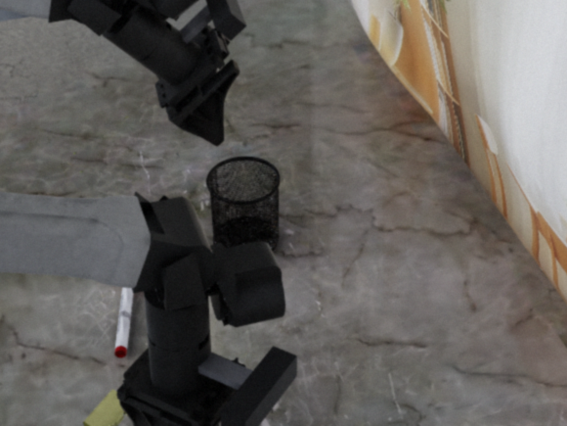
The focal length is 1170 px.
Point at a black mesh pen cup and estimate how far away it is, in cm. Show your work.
Position in the image: (268, 233)
Edges: (211, 202), (278, 204)
Apparent size = sqrt((278 - 211)^2 + (204 - 202)^2) = 67 px
True size: about 8.2 cm
Depth = focal length * true size / apparent size = 1170 * 8.2 / 67 = 143.2 cm
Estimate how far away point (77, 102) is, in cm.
173.3
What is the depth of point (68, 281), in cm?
141.2
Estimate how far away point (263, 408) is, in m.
1.020
